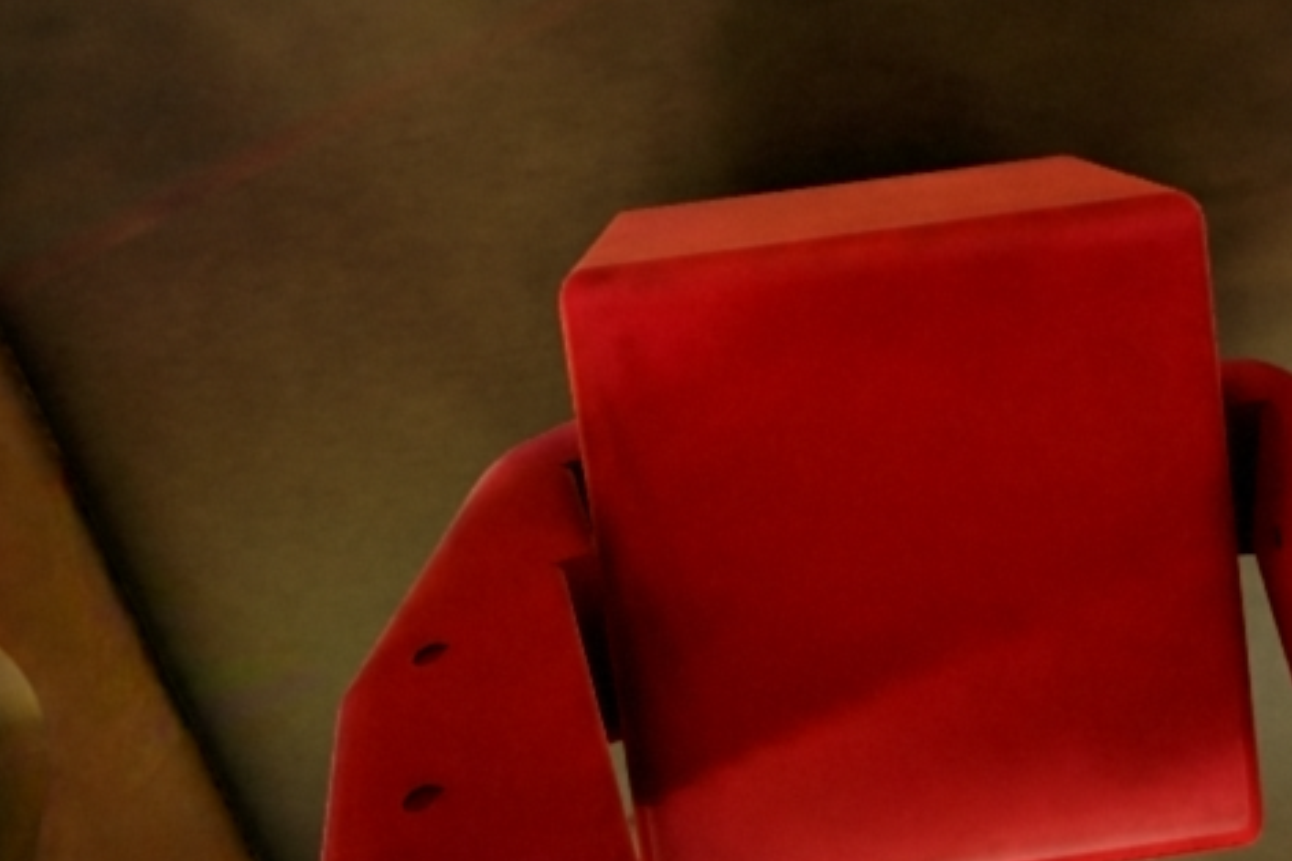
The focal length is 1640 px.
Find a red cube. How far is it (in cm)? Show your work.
Pixel: (1021, 555)
Endpoints: (603, 577), (1231, 488)
Apparent span = √((1231 - 603)² + (577 - 488)²) = 634 px
Physical span ≈ 3.5 cm
Depth = focal length × physical span / apparent span = 1640 × 3.5 / 634 = 9.1 cm
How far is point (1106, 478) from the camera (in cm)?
9.1
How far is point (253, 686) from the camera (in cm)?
16.1
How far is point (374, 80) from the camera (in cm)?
14.3
